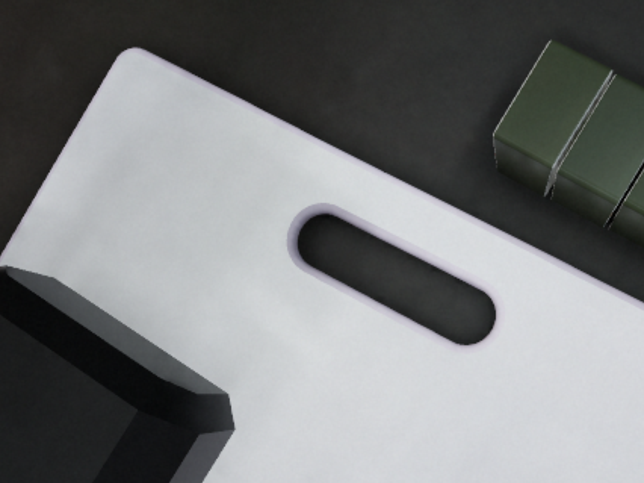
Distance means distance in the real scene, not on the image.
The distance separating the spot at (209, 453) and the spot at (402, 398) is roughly 0.101 m.
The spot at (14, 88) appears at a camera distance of 0.306 m.
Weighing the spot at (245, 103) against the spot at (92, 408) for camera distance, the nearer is the spot at (92, 408).
